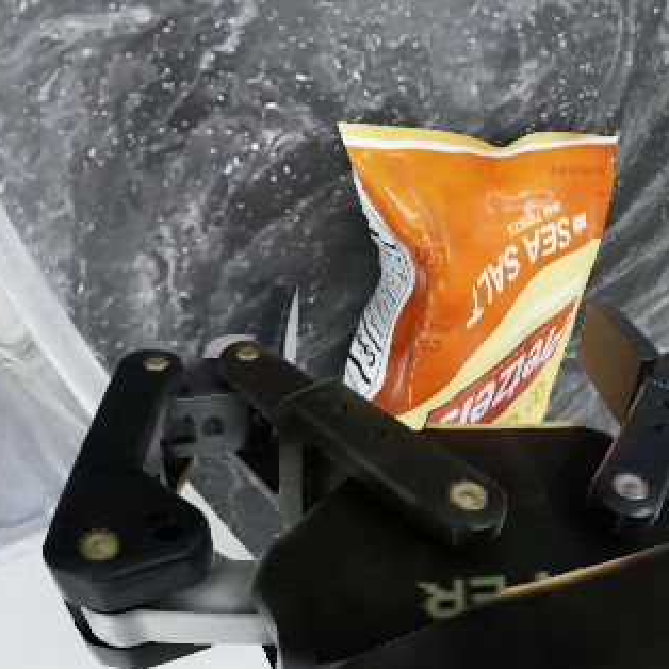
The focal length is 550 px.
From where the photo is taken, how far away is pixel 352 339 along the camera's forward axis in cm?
18.7

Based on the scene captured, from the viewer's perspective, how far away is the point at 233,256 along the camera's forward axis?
0.530 feet

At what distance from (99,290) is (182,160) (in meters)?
0.05

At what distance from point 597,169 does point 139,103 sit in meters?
0.16

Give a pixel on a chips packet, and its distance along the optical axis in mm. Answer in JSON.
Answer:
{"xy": [488, 329], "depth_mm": 152}

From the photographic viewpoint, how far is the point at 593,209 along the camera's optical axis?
18.2cm

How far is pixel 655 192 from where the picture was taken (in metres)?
0.20

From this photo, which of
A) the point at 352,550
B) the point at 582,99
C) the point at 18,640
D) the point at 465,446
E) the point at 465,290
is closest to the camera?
the point at 352,550

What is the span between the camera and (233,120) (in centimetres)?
14.3

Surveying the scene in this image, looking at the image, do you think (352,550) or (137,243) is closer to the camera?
(352,550)

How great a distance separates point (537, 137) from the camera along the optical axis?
0.511 ft

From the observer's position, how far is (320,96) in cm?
14.7

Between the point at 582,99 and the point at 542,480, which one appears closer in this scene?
the point at 542,480

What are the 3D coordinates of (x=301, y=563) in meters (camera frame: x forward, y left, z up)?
(0.071, 0.004, -0.031)

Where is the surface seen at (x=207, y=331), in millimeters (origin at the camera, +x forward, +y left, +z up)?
(170, 39, 1)

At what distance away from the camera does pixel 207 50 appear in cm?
13.2

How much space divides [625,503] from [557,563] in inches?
0.51

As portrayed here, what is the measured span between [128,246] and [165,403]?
0.07 meters
